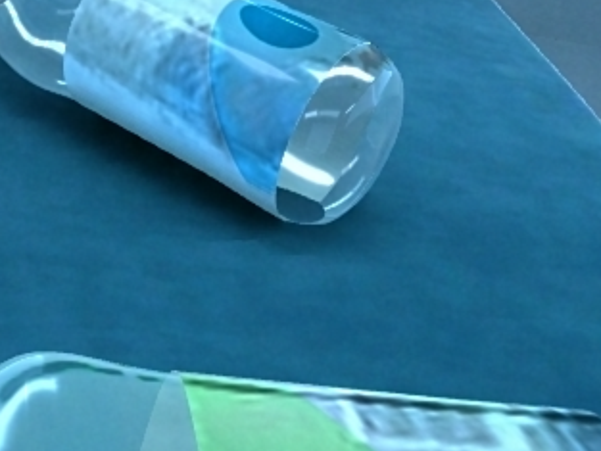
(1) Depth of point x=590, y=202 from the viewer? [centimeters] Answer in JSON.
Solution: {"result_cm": 43.3}
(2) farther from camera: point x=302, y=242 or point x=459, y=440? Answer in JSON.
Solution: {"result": "point x=302, y=242"}
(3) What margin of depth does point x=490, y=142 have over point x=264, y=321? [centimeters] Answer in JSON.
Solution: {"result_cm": 14.4}
